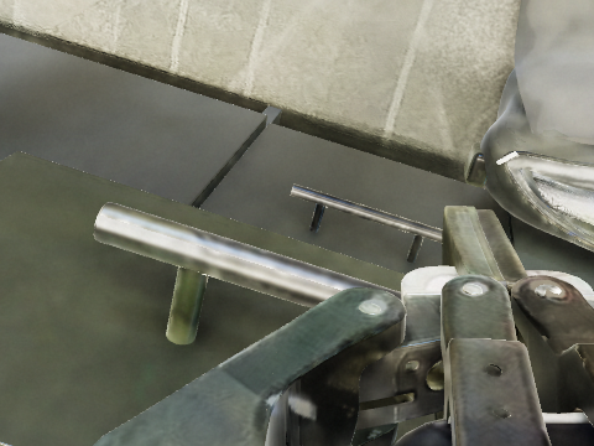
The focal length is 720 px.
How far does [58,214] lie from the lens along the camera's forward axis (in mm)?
268

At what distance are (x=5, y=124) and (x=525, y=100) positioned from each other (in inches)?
20.34

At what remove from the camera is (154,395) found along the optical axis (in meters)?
0.199

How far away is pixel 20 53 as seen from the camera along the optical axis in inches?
34.81

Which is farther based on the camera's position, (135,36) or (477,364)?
(135,36)

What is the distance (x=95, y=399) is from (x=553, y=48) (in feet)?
2.479

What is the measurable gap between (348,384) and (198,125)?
730mm

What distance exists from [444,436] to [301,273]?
110mm

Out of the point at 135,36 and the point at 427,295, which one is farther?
the point at 135,36

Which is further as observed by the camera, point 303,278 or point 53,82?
point 53,82

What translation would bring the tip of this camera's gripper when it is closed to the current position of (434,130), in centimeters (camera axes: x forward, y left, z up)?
(78.2, -14.4, 12.8)

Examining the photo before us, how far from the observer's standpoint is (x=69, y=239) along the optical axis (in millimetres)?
256

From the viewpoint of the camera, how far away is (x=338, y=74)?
3.108ft

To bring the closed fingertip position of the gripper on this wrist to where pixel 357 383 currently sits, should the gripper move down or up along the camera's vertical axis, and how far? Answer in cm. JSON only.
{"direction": "down", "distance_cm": 1.9}

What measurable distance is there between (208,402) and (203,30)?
2.998 ft

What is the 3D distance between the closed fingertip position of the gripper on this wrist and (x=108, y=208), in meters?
0.100

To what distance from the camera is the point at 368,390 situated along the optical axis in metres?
0.123

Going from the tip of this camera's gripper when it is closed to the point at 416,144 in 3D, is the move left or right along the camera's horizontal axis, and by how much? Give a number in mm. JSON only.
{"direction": "right", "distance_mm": 122}

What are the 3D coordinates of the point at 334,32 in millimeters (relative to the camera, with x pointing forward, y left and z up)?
(925, -49, 244)

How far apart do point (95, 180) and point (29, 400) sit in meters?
0.128

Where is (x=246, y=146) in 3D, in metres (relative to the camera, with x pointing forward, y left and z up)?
(0.828, 0.057, 0.087)

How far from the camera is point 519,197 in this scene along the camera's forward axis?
716mm

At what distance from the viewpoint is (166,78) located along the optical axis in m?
1.004

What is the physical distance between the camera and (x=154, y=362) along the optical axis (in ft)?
0.691

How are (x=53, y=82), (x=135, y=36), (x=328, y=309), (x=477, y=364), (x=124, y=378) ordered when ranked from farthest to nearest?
(x=135, y=36), (x=53, y=82), (x=124, y=378), (x=328, y=309), (x=477, y=364)

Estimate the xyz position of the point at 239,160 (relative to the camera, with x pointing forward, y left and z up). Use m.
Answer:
(0.776, 0.061, 0.067)

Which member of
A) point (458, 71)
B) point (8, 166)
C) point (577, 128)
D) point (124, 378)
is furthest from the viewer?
point (458, 71)
